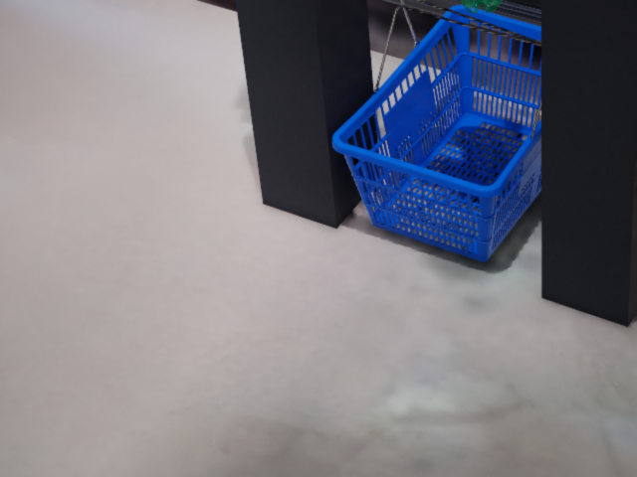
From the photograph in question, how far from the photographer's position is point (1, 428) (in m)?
2.630

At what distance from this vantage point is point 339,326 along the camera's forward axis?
273.0cm

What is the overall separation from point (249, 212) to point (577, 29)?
76.1cm

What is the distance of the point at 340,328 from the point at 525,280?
0.962ft

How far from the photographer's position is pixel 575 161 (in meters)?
2.526

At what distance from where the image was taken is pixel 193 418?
2613 mm

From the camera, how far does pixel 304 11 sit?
262.8 centimetres

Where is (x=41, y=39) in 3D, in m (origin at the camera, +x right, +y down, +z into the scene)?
(-0.512, -0.369, 3.362)

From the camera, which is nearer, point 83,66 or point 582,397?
point 582,397

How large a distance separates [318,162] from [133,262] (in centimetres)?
33.7

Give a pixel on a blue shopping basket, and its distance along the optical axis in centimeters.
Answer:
[526, 156], 271.1 centimeters

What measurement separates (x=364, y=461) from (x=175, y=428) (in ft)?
0.924

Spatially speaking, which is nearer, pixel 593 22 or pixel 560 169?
pixel 593 22

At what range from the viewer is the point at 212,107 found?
3.162 metres

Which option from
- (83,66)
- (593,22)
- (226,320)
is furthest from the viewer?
(83,66)

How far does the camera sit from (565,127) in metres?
2.497

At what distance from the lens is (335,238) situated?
287.9 centimetres

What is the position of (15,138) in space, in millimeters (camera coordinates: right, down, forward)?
(-524, -173, 3143)
